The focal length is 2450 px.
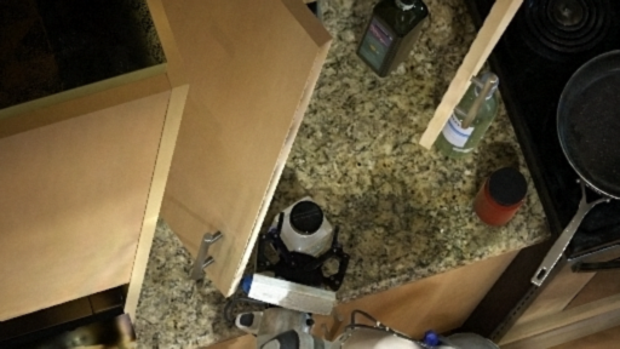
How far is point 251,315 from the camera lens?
3923 mm

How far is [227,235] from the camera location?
326.7 cm

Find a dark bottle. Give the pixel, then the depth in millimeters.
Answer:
(382, 52), 4150 millimeters

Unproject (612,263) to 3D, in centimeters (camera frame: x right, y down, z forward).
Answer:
(52.0, 15.3, 421.5)

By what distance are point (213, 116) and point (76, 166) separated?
0.397 metres

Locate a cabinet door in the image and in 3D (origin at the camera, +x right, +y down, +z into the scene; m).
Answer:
[472,58], at (0.215, -0.153, 3.230)

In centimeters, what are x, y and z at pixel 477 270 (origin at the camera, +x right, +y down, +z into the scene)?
(30.6, 17.6, 447.0)

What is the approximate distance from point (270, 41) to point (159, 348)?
1.515 meters

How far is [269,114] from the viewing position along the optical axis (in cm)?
277.9

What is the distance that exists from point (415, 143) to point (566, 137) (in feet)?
0.845

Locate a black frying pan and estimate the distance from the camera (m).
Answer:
[593, 97], 4.213 m

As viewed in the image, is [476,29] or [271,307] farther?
[476,29]

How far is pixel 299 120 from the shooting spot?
9.021 feet

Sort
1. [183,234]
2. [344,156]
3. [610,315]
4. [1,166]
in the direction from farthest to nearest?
[610,315]
[344,156]
[183,234]
[1,166]

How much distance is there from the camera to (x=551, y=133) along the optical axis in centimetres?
420.1

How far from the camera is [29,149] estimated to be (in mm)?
2489

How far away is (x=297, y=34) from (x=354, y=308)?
1920mm

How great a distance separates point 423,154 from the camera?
4.212 m

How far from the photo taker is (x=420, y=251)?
13.649ft

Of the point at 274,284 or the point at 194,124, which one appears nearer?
the point at 194,124
